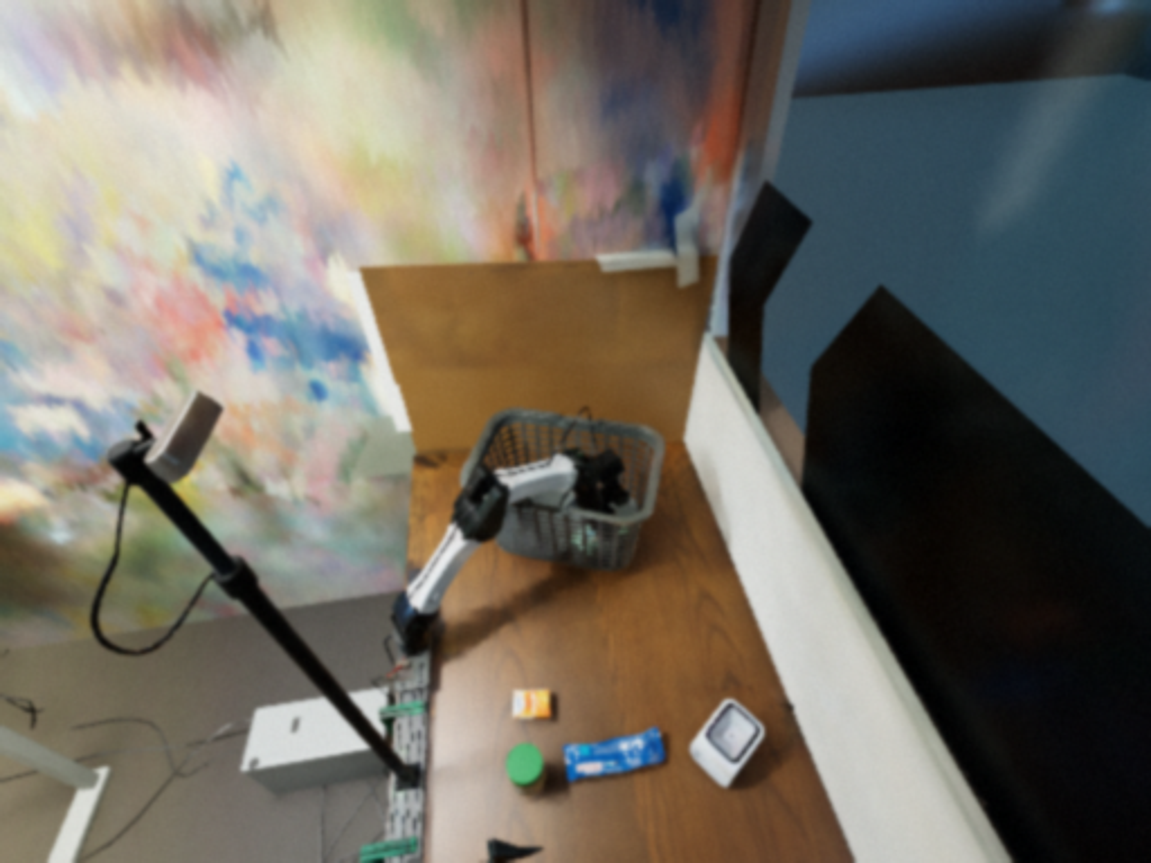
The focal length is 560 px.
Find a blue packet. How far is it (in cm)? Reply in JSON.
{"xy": [619, 756], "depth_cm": 107.7}
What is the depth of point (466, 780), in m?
1.069
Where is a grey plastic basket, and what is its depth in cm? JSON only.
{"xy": [558, 553], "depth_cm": 134.9}
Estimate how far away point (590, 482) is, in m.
1.224
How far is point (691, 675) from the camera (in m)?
1.202
